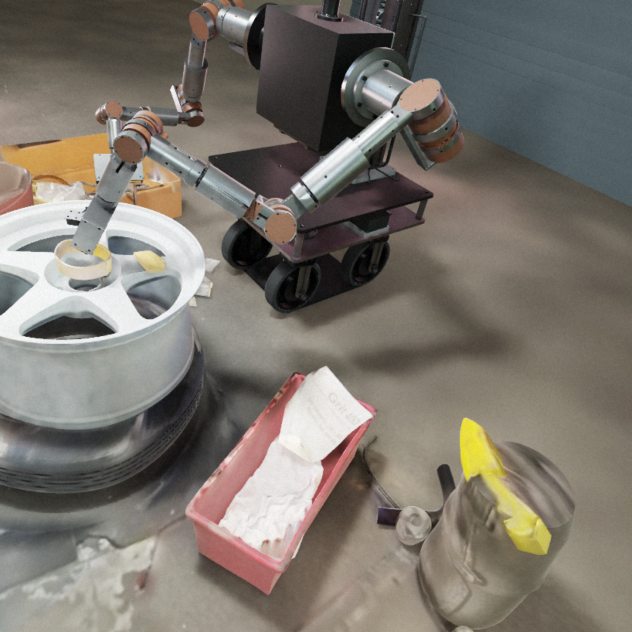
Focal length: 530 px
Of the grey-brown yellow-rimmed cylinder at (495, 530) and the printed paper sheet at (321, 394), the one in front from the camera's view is the grey-brown yellow-rimmed cylinder.
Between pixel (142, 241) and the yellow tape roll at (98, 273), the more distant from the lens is pixel (142, 241).
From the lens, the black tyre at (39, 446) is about 98 cm away.
